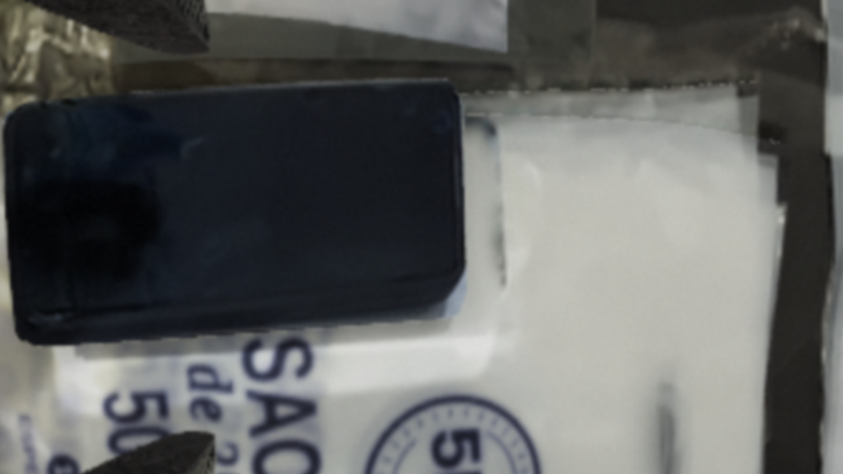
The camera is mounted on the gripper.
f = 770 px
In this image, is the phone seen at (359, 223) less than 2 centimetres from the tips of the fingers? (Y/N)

N.

